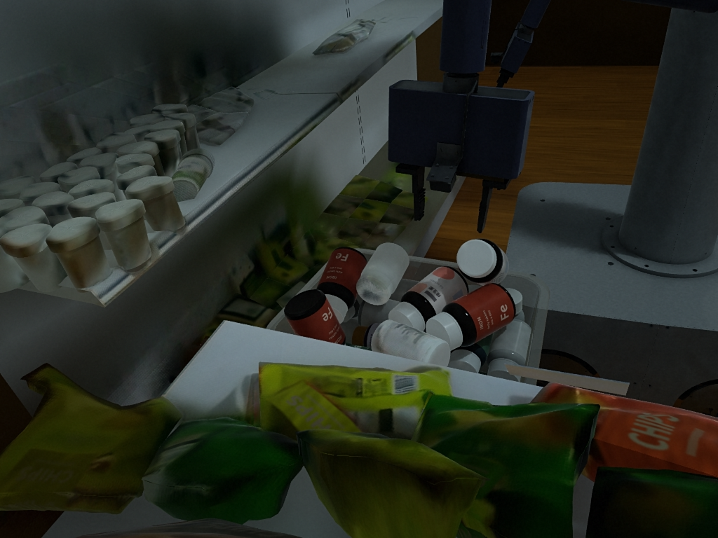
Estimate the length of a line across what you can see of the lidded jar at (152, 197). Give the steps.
Actual size ≈ 7.2 cm
Edges: (146, 177), (162, 230)
Size in the image = √((162 - 146)² + (230 - 177)²) = 55 px
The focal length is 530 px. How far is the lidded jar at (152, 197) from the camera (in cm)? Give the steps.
Distance from the camera = focal length × actual size / size in the image = 530 × 7.2 / 55 = 69.4 cm
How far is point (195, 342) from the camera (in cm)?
121.6
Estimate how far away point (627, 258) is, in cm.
112.6
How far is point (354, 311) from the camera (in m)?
0.814
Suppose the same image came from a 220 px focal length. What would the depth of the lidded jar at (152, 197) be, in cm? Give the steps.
Distance from the camera = focal length × actual size / size in the image = 220 × 7.2 / 55 = 28.8 cm
